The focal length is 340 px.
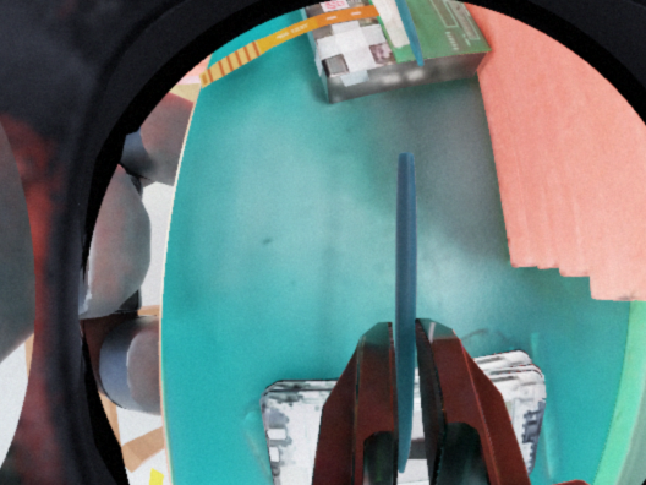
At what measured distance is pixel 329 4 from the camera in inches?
6.69

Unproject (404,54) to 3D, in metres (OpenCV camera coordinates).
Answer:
(0.039, -0.102, 0.160)

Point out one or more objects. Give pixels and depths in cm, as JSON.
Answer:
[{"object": "rectangular box", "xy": [378, 50], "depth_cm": 16.3}, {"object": "screen assembly", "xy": [499, 358], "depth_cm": 16.3}]

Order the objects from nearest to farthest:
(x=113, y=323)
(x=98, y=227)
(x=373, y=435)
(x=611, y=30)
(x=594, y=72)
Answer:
1. (x=611, y=30)
2. (x=373, y=435)
3. (x=594, y=72)
4. (x=98, y=227)
5. (x=113, y=323)

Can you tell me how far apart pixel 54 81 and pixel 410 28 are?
0.19m

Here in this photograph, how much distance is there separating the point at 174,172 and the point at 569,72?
0.34m

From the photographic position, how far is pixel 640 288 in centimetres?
7.2

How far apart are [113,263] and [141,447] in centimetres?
58.1

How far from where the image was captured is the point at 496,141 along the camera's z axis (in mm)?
175

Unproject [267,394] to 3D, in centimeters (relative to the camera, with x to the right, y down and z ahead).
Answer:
(-3.0, 7.6, 16.1)

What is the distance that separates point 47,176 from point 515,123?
0.630ft

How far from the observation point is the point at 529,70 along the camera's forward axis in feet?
0.41

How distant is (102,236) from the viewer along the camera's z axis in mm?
228

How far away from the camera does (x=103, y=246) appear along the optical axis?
0.747 ft

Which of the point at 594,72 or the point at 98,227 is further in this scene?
the point at 98,227

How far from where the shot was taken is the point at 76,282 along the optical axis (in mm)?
14

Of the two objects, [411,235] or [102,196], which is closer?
[102,196]

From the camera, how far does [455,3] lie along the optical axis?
0.16m
